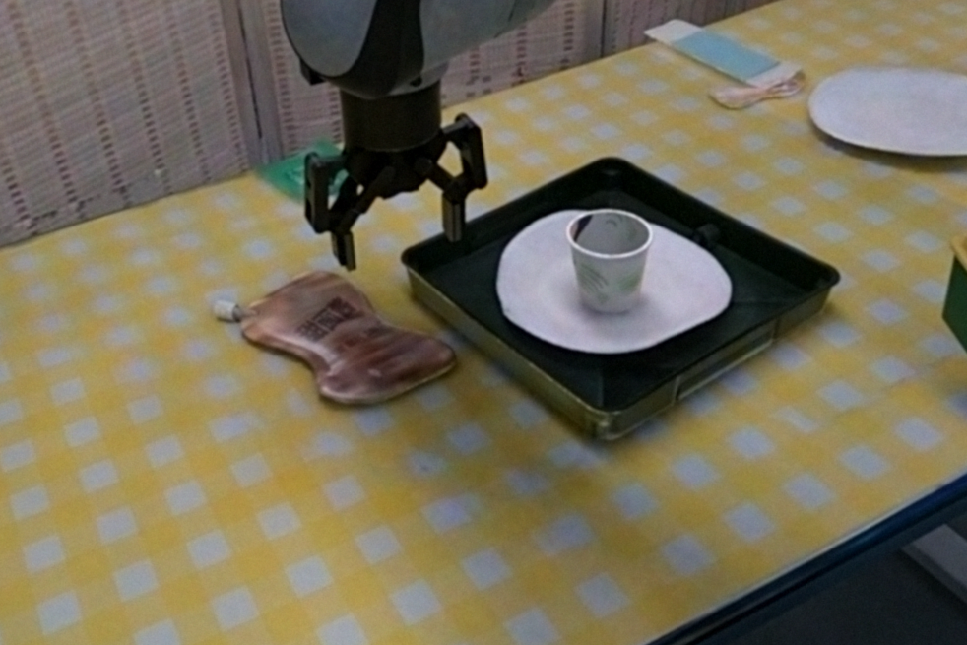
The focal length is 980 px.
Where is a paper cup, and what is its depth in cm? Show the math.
Location: (607, 288)
Edge pixels: (610, 209), (610, 312)
Span in pixels = 312 − 209 = 103 px
Physical span ≈ 8.9 cm
Distance = focal length × physical span / span in pixels = 980 × 8.9 / 103 = 84.7 cm
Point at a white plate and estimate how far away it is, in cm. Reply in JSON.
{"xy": [884, 109], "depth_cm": 108.9}
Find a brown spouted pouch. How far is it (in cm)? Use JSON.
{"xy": [350, 358], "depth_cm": 82.9}
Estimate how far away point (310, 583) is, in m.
0.671
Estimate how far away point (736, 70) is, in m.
1.188
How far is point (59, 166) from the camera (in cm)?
116.3
